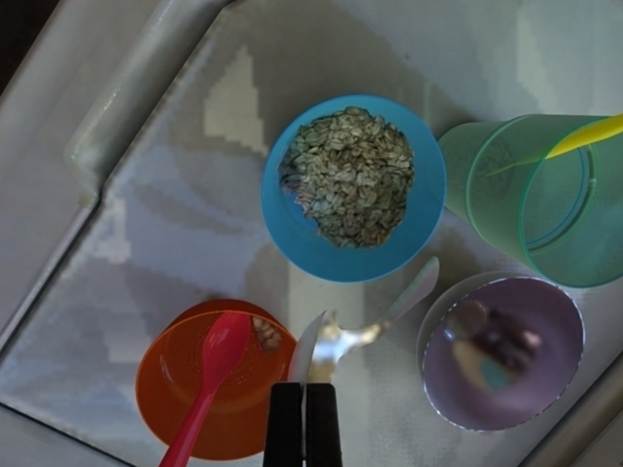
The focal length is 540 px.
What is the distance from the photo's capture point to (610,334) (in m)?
0.477

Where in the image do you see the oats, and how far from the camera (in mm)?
[396,144], 363 mm

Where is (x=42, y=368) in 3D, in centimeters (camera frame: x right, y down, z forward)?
(-19.7, 9.9, 38.9)

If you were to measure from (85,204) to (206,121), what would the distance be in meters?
0.099

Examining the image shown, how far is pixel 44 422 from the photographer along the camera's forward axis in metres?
0.404

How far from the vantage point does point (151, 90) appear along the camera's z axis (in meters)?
0.369

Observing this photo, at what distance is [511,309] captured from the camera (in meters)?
0.429

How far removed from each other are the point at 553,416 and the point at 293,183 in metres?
0.332

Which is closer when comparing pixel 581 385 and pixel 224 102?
pixel 224 102

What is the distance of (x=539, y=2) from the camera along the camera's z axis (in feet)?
1.257

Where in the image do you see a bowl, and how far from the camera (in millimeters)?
(495,327), 439 millimeters

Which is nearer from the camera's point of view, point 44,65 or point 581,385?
point 44,65

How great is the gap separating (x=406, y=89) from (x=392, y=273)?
5.28 inches

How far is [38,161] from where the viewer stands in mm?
353

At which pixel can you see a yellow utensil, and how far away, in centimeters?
(596, 130), 23.6 centimeters

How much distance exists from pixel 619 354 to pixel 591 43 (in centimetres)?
27.7

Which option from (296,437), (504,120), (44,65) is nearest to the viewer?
(296,437)

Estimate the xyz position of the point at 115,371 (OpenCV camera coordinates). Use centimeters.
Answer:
(-14.7, 10.4, 39.9)

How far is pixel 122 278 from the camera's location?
0.380m

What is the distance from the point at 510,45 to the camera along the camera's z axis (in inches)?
15.18
